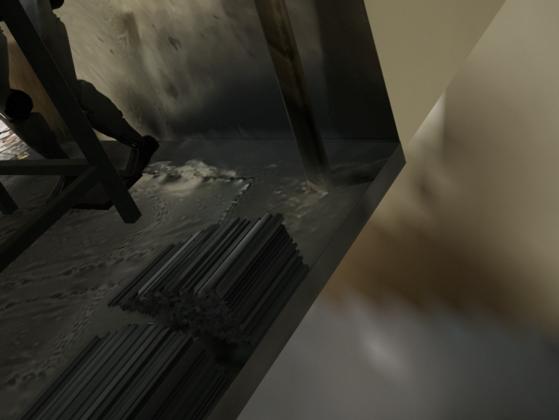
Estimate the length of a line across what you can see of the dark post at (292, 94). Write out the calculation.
Actual size ≈ 6.9 cm
Edge pixels: (282, 97), (308, 90)
Size in the image = √((308 - 282)² + (97 - 90)²) = 27 px
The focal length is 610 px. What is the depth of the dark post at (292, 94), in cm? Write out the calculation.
Depth = focal length × actual size / size in the image = 610 × 6.9 / 27 = 155.9 cm
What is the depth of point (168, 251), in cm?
164.2
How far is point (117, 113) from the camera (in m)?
1.978
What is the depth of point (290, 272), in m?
1.329
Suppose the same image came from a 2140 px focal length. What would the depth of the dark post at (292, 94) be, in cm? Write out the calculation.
Depth = focal length × actual size / size in the image = 2140 × 6.9 / 27 = 546.9 cm
